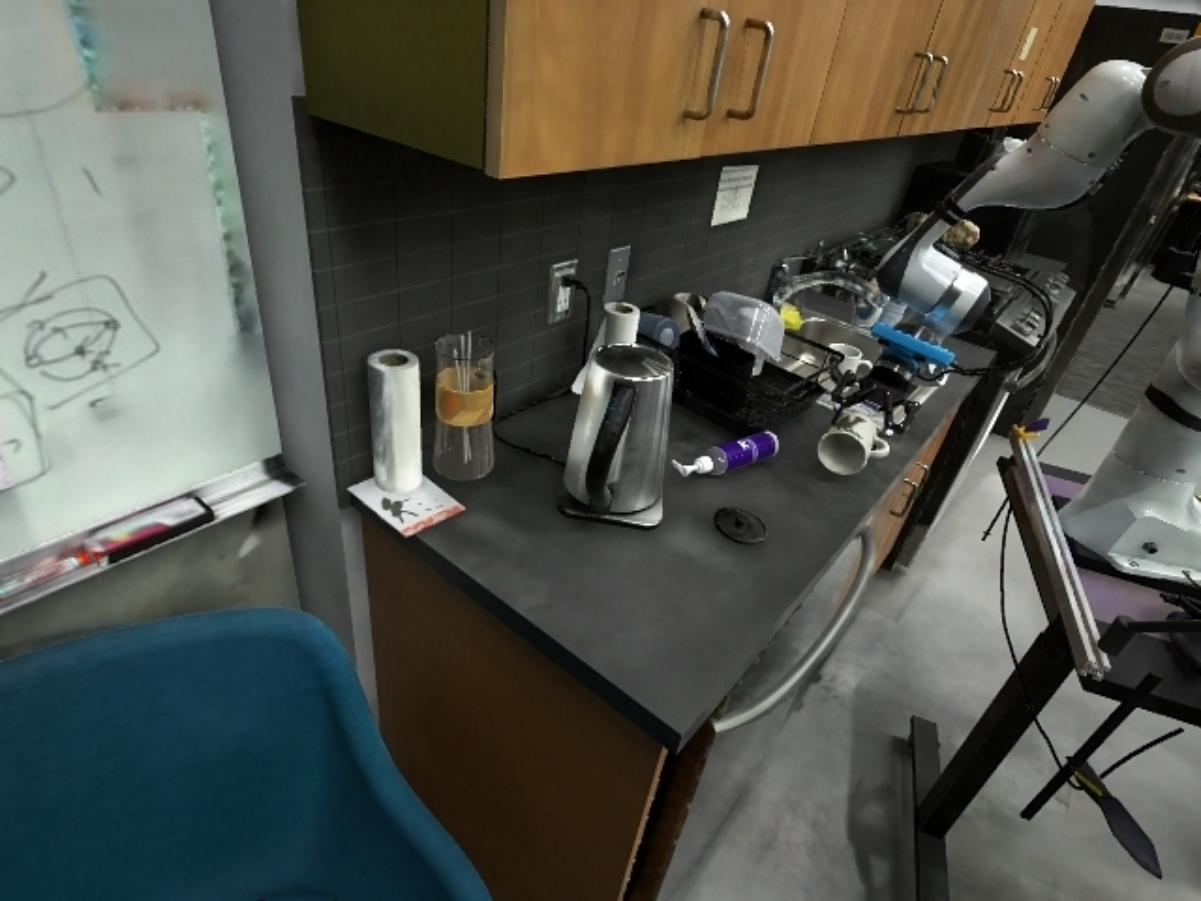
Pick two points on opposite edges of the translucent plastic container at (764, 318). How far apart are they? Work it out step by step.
Physical size ≈ 17.6 cm
Edge pixels: (707, 301), (782, 340)
Size in the image = sqrt((782 - 707)^2 + (340 - 301)^2) = 85 px
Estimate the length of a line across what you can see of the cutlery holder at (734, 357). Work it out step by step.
Physical size ≈ 12.2 cm
Edge pixels: (698, 397), (726, 340)
Size in the image = sqrt((726 - 698)^2 + (397 - 340)^2) = 64 px
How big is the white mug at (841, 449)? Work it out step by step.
Physical size ≈ 11.0 cm
Edge pixels: (822, 463), (876, 427)
Size in the image = sqrt((876 - 822)^2 + (463 - 427)^2) = 65 px
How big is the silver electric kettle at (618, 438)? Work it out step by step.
Physical size ≈ 25.1 cm
Edge pixels: (609, 513), (630, 343)
Size in the image = sqrt((630 - 609)^2 + (513 - 343)^2) = 171 px
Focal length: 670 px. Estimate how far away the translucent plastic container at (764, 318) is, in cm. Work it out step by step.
Depth = focal length * physical size / size in the image = 670 * 17.6 / 85 = 138.7 cm
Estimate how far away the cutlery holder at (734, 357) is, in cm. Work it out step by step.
Depth = focal length * physical size / size in the image = 670 * 12.2 / 64 = 127.7 cm
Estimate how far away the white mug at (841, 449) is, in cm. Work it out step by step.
Depth = focal length * physical size / size in the image = 670 * 11.0 / 65 = 113.4 cm
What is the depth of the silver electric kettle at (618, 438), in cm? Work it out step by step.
Depth = focal length * physical size / size in the image = 670 * 25.1 / 171 = 98.3 cm
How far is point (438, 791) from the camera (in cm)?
128.1
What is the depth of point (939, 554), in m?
2.467
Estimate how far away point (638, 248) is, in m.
1.350
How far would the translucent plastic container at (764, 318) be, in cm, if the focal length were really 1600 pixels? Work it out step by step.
Depth = focal length * physical size / size in the image = 1600 * 17.6 / 85 = 331.3 cm
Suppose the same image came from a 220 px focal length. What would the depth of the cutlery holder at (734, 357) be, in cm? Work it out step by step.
Depth = focal length * physical size / size in the image = 220 * 12.2 / 64 = 41.9 cm
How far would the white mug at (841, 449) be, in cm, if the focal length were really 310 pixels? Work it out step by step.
Depth = focal length * physical size / size in the image = 310 * 11.0 / 65 = 52.5 cm
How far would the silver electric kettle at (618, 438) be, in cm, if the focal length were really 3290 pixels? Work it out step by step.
Depth = focal length * physical size / size in the image = 3290 * 25.1 / 171 = 482.9 cm
